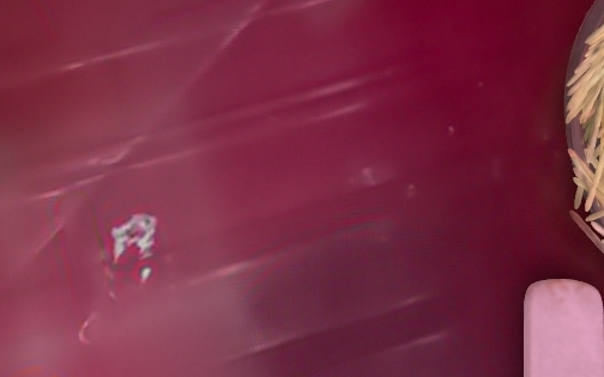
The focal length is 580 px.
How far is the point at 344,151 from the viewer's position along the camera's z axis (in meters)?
0.197

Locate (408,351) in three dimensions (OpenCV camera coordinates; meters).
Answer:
(0.034, 0.053, 0.185)

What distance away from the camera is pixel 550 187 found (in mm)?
194

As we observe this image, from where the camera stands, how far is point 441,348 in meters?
0.185

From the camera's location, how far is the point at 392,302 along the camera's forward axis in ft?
0.616

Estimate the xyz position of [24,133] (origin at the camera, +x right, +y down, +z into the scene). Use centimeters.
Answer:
(-9.4, -1.9, 19.8)

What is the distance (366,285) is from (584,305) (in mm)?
69

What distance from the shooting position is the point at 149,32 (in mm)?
204

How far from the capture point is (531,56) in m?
0.203

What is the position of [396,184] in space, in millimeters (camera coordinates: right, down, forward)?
(32, -1, 195)

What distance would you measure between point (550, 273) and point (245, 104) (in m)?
0.118

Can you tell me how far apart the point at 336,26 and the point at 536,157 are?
83 mm

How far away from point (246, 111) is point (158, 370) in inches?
3.54

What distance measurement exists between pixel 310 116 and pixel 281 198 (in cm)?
3.0

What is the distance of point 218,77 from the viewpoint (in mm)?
201

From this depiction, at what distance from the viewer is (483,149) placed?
0.646 feet

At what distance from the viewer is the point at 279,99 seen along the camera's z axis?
7.87 inches

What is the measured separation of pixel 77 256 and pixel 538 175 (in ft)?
0.515
